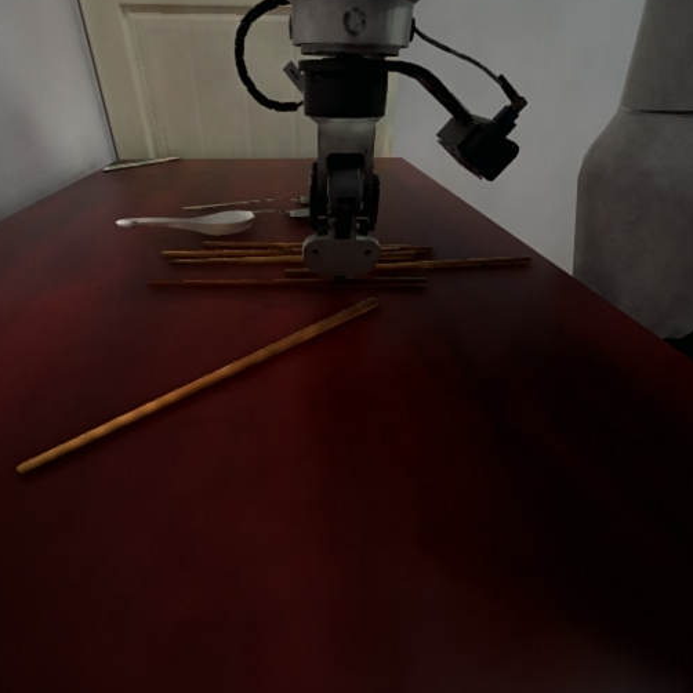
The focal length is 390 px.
1. From this vantage point, how far off is the white ceramic spoon seen at <229, 227>, in cm?
41.6 centimetres.
2. How far is pixel <688, 91> from me, looking through this camera, in cm?
30.1 centimetres.
3. What distance is pixel <323, 13> from the camera at, in cm?
20.4 centimetres.
4. What's the depth to pixel <692, 42>, in cm?
29.1 centimetres.
5. Pixel <314, 177> and pixel <377, 69>: which is further from the camera?
Pixel <314, 177>.
